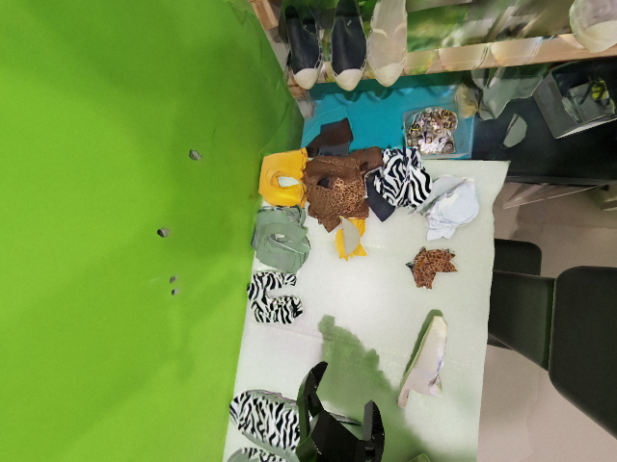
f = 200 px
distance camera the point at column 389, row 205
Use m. about 0.525 meters
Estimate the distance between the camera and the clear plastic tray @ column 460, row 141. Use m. about 0.601 meters
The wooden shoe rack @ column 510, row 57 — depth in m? about 0.391 meters
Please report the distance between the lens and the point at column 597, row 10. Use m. about 0.342 meters
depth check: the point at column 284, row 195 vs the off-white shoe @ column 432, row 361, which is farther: the point at column 284, row 195
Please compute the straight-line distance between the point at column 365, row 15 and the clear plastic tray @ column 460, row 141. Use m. about 0.432 meters
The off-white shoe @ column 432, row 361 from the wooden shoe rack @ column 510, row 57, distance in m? about 0.636 meters
